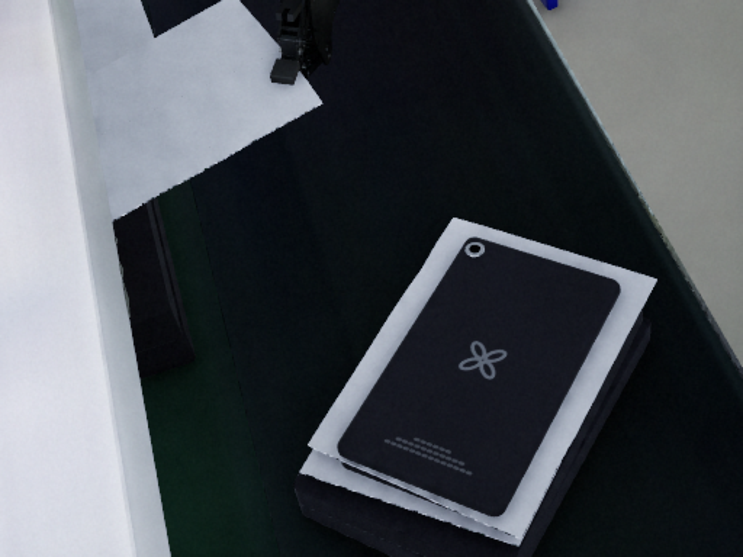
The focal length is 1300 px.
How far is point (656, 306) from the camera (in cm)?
99.9
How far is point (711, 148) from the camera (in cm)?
213.6
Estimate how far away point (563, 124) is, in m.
1.143
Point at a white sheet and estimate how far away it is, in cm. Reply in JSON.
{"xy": [614, 335], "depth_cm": 90.2}
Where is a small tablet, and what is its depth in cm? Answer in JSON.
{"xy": [481, 431], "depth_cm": 85.3}
